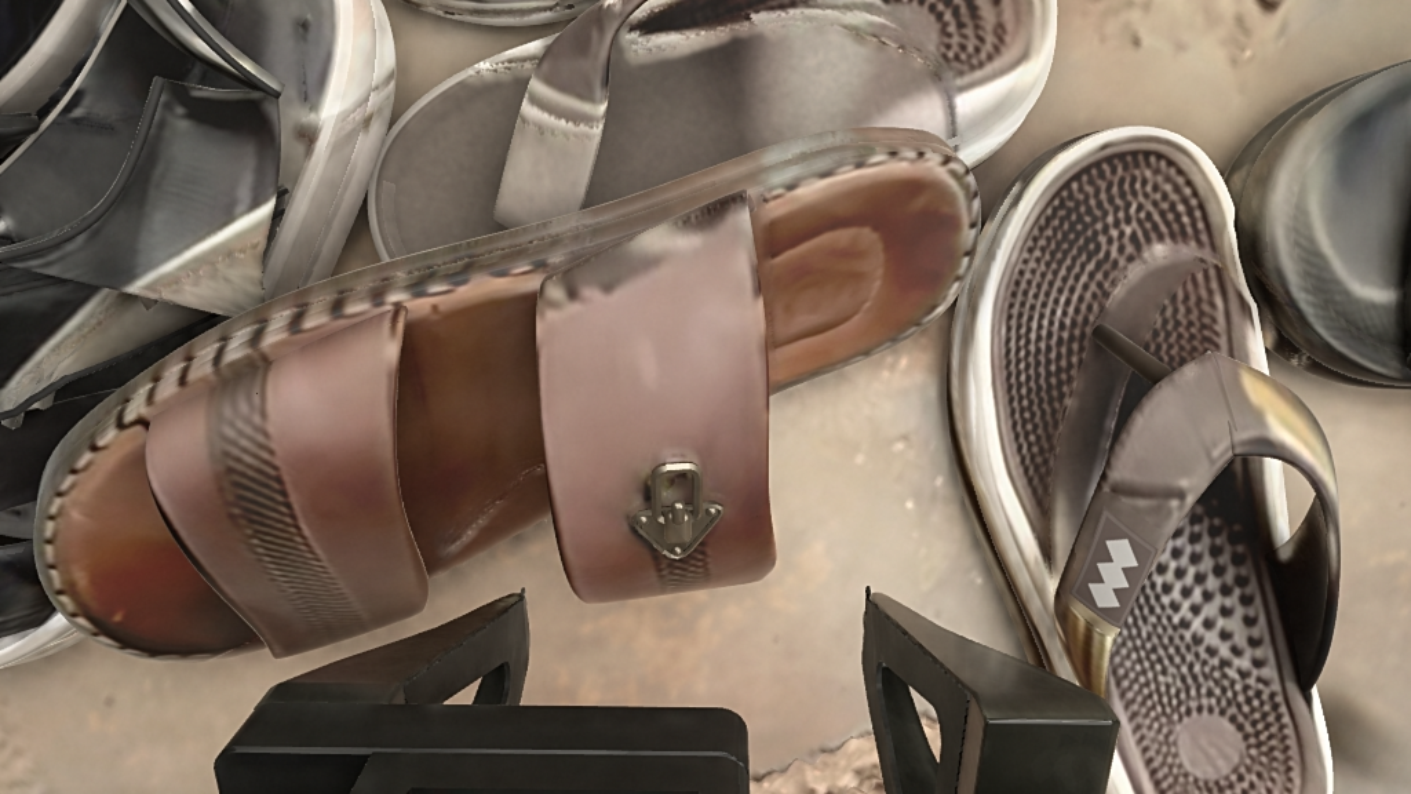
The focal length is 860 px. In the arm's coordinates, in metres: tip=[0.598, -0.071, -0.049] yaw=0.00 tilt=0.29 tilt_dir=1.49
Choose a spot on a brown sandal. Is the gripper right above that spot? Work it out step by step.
Brown sandal: at (518, 392)
Spot straight below the gripper: (693, 573)
Gap right in the picture: about -0.052 m
Gap up in the picture: about 0.049 m
Picture right, in the arm's axes = (cos(yaw), sin(yaw)) = (cos(0.00), sin(0.00)) = (1.000, 0.000)
Picture up, in the arm's axes = (-sin(yaw), cos(yaw)) = (0.000, 1.000)
Move = gap right * picture right + gap up * picture up = -0.052 * (1.000, 0.000) + 0.049 * (0.000, 1.000) = (-0.052, 0.049) m
New position = tip + move = (0.598, -0.071) + (-0.052, 0.049) = (0.546, -0.022) m
Distance to move = sqrt((-0.052)^2 + 0.049^2) = 0.071 m
Lined up (within 0.02 m)? 0.071 >= 0.02, so no
